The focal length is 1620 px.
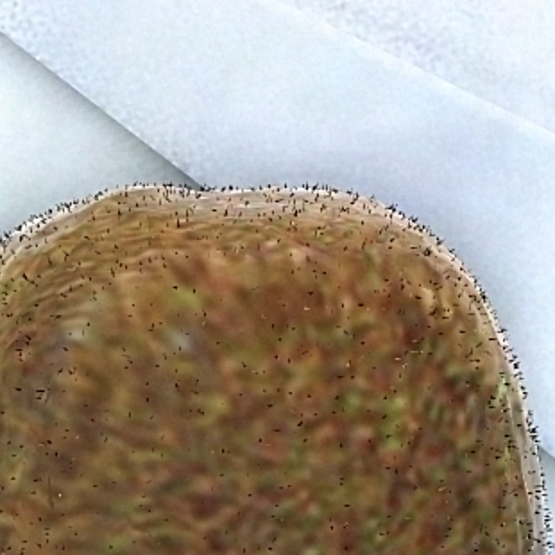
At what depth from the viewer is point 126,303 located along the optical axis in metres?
0.11

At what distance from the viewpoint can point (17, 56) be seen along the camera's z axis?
161 millimetres

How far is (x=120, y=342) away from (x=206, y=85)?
2.22 inches

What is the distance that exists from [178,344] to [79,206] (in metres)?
0.02

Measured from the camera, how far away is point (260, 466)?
0.10 meters

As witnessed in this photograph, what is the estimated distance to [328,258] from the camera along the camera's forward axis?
0.370 feet

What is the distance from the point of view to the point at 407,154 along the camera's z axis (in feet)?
0.52

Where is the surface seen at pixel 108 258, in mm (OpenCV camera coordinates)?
(-12, -1, 112)

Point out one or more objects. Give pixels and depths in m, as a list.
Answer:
- brown kiwi [156, 471]: 0.104 m

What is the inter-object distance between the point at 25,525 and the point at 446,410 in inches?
1.16

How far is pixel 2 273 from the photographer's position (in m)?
0.12

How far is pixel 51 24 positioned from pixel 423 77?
37 millimetres

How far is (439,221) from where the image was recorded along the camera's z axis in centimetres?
15.8

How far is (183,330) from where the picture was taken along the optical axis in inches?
4.22

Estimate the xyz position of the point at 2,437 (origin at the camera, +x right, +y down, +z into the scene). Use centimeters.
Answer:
(-1.9, 1.1, 11.0)
